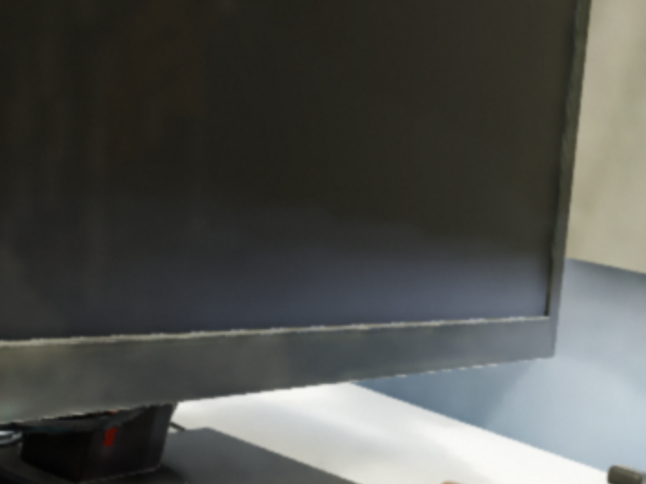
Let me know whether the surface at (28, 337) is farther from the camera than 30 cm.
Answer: Yes
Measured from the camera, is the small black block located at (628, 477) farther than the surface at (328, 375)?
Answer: Yes
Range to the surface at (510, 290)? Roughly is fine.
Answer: 77 cm
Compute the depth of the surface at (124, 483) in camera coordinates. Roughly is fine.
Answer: 62 cm
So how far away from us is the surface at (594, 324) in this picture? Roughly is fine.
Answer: 103 cm
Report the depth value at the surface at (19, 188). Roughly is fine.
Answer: 42 cm
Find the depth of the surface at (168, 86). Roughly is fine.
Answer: 48 cm
